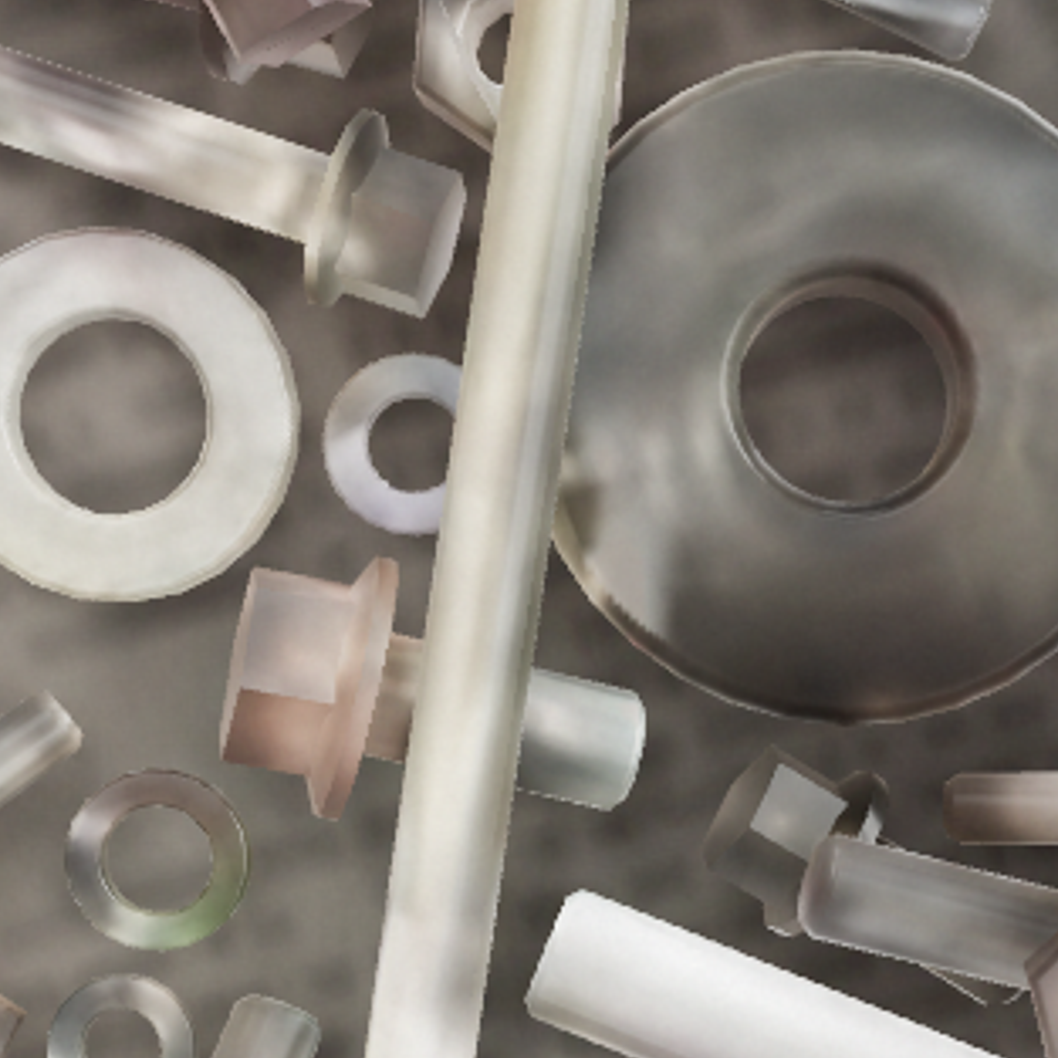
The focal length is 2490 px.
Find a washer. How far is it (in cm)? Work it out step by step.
Pixel: (241, 444)
Opposite edges: (9, 567), (211, 263)
Size in pixels = √((211 - 9)² + (567 - 263)²) = 365 px
True size ≈ 2.2 cm
Distance = focal length · true size / size in pixels = 2490 · 2.2 / 365 = 15.0 cm
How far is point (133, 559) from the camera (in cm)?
15.4
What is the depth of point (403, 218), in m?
0.15
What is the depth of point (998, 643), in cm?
14.8
